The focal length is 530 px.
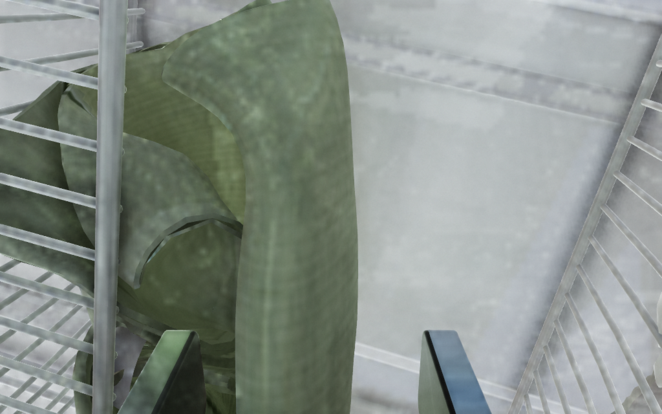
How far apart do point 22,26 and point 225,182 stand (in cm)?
11.9

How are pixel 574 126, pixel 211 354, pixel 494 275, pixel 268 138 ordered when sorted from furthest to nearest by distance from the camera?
pixel 494 275 → pixel 574 126 → pixel 211 354 → pixel 268 138

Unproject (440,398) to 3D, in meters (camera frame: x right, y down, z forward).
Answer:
(0.020, 0.035, 0.097)

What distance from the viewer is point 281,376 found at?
0.093 meters

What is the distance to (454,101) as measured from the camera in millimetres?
210

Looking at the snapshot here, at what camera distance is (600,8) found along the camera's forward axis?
7.51 inches

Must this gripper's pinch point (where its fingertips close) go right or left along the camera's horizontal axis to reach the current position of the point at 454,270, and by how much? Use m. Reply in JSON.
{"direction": "right", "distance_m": 0.059}

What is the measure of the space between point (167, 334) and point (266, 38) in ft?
0.210

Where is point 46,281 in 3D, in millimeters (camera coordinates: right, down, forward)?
(-158, 42, 296)

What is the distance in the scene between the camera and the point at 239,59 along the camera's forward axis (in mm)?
84

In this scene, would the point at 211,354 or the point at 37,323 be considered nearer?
the point at 211,354

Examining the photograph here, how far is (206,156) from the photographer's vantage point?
22.3 cm

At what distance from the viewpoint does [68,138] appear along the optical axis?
11.0 cm

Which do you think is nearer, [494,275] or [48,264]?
[48,264]

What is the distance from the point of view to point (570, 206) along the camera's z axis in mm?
213

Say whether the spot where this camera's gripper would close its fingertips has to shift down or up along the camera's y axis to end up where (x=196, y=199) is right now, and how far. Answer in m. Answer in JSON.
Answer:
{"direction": "up", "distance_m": 0.037}

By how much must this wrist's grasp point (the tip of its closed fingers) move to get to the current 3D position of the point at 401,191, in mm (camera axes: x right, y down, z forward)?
(34, -41, 105)

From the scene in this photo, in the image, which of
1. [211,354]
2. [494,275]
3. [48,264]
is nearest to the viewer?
[48,264]

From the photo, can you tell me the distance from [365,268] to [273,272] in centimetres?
15.9

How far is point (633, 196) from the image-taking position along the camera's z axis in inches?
8.14

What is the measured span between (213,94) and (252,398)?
5.3 centimetres

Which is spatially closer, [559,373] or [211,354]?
[211,354]

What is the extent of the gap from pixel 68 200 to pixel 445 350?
0.086 meters

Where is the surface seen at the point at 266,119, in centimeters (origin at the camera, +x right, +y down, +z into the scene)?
(-1.0, -1.3, 8.1)

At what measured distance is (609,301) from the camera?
8.78 inches

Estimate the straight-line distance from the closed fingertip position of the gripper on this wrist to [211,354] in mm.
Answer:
44

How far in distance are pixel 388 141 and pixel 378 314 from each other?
83 mm
